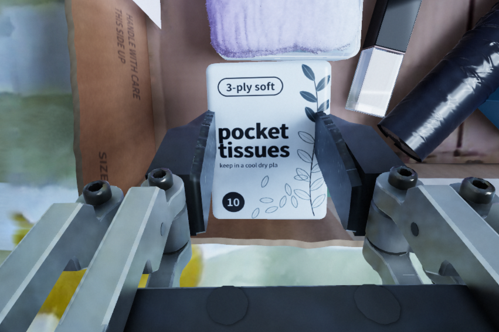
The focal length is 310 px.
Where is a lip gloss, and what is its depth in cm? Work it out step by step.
Pixel: (383, 50)
Endpoints: (364, 41), (405, 54)
Size in the image = sqrt((405 - 364)^2 + (54 - 41)^2) = 43 px
Physical size ≈ 2.7 cm
Depth = focal length * physical size / size in the image = 310 * 2.7 / 43 = 19.5 cm
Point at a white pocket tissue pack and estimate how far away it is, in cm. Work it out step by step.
Pixel: (261, 154)
Endpoints: (268, 61), (268, 218)
Size in the image = 218 - 61 = 157 px
Physical size ≈ 6.2 cm
Depth = focal length * physical size / size in the image = 310 * 6.2 / 157 = 12.2 cm
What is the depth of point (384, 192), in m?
0.065
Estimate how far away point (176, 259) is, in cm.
7.1
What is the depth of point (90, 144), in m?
0.139
